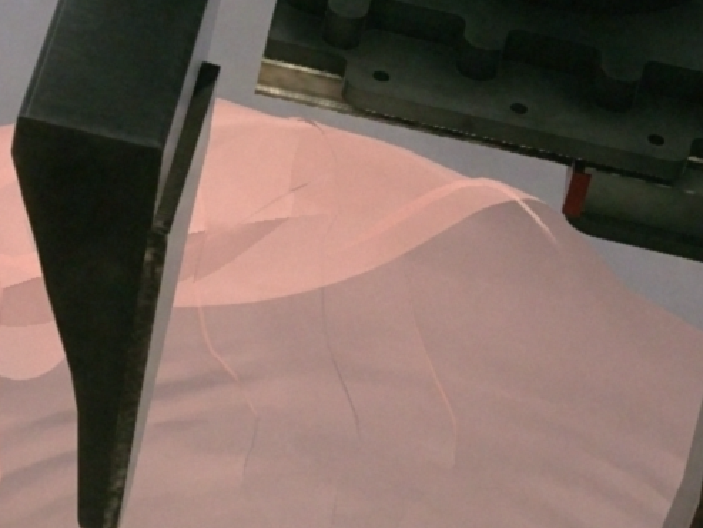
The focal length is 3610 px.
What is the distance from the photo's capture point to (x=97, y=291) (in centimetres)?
53.6

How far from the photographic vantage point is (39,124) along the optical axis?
51.9 centimetres

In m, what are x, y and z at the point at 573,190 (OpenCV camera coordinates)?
(0.032, -0.010, 0.515)

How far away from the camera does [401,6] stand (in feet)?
1.695

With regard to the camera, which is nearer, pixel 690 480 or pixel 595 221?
pixel 595 221

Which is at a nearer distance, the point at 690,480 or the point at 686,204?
the point at 686,204

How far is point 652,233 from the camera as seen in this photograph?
517 mm

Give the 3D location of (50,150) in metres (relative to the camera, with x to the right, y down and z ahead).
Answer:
(-0.043, -0.016, 0.521)

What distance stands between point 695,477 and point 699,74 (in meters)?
0.071

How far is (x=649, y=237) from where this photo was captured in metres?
0.517

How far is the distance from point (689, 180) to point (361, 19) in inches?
2.05

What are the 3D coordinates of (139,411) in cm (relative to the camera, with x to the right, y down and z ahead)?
(-3.2, 2.3, 55.0)

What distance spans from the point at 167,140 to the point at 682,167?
7.5 centimetres

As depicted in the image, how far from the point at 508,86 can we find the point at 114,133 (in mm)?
57

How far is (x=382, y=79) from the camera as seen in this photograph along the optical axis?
51.3 centimetres

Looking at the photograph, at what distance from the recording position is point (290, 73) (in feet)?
1.692

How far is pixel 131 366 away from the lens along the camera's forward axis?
0.544 meters

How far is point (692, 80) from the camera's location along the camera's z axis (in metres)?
0.518

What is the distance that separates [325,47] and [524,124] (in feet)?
0.100
